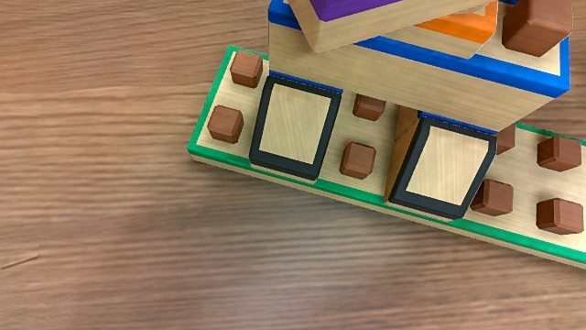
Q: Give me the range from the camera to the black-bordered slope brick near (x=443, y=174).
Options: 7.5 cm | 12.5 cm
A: 12.5 cm
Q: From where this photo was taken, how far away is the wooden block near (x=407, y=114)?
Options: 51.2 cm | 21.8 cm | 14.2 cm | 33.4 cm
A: 14.2 cm
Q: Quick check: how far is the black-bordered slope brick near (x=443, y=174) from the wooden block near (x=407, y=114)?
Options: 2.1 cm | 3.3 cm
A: 3.3 cm
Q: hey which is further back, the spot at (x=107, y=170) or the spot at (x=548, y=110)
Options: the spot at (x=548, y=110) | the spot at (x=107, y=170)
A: the spot at (x=548, y=110)
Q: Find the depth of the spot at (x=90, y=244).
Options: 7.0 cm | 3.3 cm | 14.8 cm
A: 14.8 cm
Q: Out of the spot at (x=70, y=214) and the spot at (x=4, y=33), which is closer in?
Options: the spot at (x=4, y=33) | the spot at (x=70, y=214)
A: the spot at (x=70, y=214)
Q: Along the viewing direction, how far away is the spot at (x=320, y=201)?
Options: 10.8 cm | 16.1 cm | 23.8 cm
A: 16.1 cm
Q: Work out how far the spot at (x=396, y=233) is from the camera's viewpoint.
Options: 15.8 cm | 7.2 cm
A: 15.8 cm
